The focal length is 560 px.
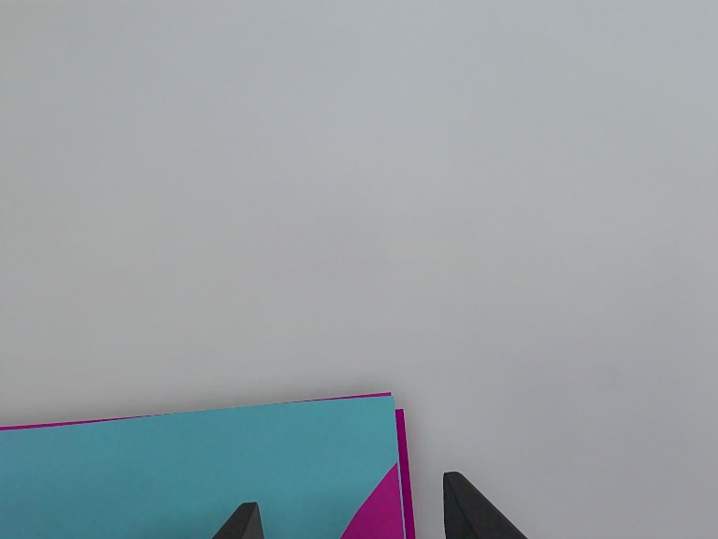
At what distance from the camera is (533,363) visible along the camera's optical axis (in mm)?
162

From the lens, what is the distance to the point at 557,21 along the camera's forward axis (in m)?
0.25

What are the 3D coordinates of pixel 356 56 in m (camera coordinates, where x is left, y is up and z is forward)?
(0.001, 0.091, 0.242)

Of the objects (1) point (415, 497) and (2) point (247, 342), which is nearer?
(1) point (415, 497)

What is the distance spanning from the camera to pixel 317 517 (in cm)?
13.2

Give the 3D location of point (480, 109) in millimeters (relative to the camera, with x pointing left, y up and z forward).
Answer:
(-47, 62, 221)

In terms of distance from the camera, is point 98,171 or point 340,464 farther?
point 98,171

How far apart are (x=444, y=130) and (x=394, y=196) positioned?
0.125ft

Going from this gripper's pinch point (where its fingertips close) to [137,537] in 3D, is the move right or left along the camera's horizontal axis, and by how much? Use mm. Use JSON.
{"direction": "left", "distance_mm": 50}

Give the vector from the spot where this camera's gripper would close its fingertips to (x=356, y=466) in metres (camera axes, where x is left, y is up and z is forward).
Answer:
(-0.001, -0.002, 0.030)

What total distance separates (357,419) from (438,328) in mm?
41

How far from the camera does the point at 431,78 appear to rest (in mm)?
232

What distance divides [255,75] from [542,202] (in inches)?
5.09

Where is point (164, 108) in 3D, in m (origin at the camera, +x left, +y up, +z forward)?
(0.079, 0.065, 0.229)

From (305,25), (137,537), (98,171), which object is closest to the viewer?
(137,537)

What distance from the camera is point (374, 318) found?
0.17 meters

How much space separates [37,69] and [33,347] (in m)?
0.14

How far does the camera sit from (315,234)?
190 millimetres

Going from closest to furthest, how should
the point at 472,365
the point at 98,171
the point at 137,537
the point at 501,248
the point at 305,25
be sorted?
the point at 137,537, the point at 472,365, the point at 501,248, the point at 98,171, the point at 305,25

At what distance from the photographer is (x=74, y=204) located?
0.663 ft

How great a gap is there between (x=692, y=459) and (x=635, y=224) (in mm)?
77

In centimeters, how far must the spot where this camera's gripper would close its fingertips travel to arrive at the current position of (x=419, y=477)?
4.2

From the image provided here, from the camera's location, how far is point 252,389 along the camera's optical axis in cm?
16.1

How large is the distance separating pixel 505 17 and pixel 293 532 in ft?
0.75

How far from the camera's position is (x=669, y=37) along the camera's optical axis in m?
0.24

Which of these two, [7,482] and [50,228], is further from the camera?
[50,228]
